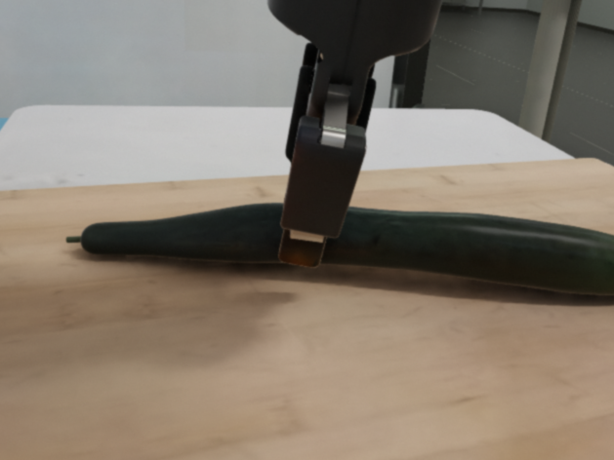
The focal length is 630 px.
Between pixel 143,28 and the dark green cucumber @ 545,253, what's the distance? No need to be exact. Don't use digits.

ninety-one centimetres

What depth would a depth sensor at the camera report for the dark green cucumber @ 545,253? No need to be exact. Don't use digits.

thirty-four centimetres

Give me the depth of pixel 109,132. No need to be exact. Don't use digits.

sixty-six centimetres

